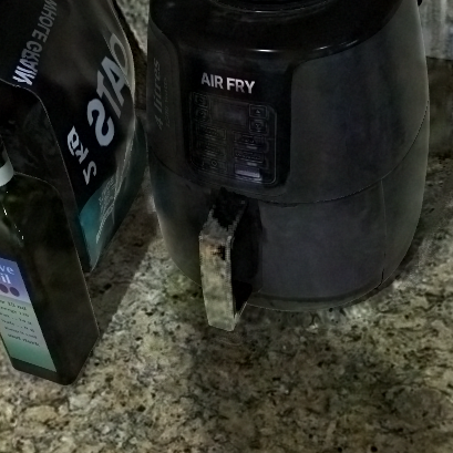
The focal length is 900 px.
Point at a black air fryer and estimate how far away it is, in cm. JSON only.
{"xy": [287, 9], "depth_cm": 75.1}
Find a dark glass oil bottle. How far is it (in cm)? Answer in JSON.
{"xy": [21, 244], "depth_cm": 76.0}
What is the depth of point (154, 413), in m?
0.865
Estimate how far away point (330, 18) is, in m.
0.740
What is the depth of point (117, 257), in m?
1.019
